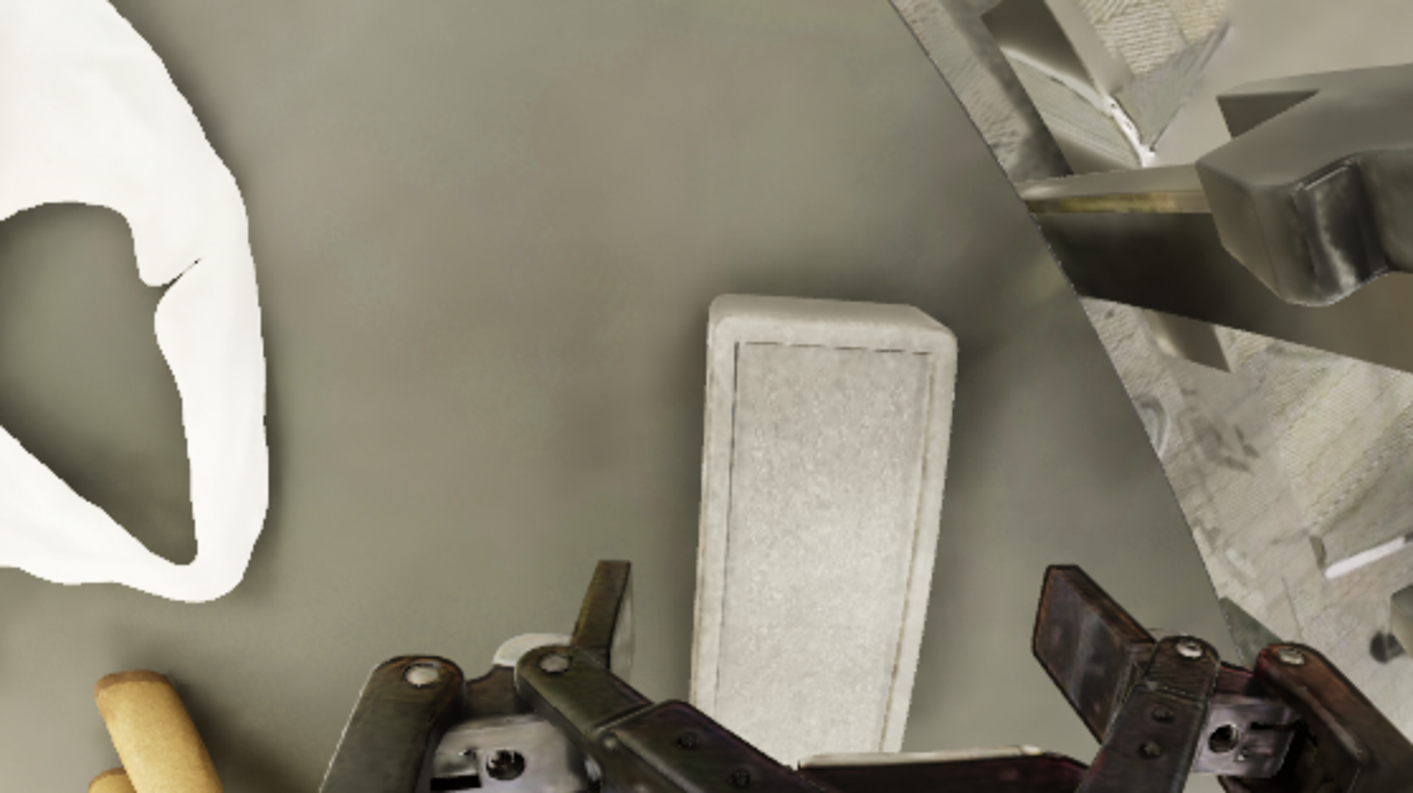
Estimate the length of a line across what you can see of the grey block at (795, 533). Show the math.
Actual size: about 5.0 cm
Opposite edges: (699, 527), (936, 542)
Size in pixels = sqrt((936 - 699)^2 + (542 - 527)^2) = 237 px
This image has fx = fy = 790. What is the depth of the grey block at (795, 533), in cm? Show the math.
Depth = focal length * actual size / size in pixels = 790 * 5.0 / 237 = 16.7 cm
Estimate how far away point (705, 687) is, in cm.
16.8
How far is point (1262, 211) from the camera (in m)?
0.10
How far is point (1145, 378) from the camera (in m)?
0.94
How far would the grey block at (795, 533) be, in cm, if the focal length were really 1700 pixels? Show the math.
Depth = focal length * actual size / size in pixels = 1700 * 5.0 / 237 = 35.9 cm
